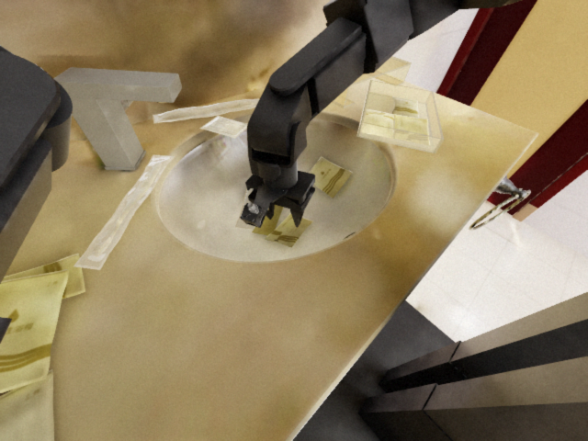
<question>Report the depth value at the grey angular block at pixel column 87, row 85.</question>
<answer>The z-distance from the camera to the grey angular block at pixel column 87, row 85 is 275 mm.</answer>
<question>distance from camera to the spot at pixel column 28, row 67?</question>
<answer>The scene depth at the spot at pixel column 28, row 67 is 153 mm.</answer>
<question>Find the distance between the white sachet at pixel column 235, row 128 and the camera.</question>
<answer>The white sachet at pixel column 235, row 128 has a depth from the camera of 456 mm.</answer>
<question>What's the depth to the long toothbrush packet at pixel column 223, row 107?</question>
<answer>From the lens, the long toothbrush packet at pixel column 223, row 107 is about 484 mm away.</answer>
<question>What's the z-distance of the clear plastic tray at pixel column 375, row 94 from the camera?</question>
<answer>From the lens, the clear plastic tray at pixel column 375, row 94 is about 609 mm away.</answer>
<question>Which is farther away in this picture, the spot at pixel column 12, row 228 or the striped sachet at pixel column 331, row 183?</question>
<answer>Measured from the camera, the farther of the spot at pixel column 12, row 228 and the striped sachet at pixel column 331, row 183 is the striped sachet at pixel column 331, row 183.</answer>
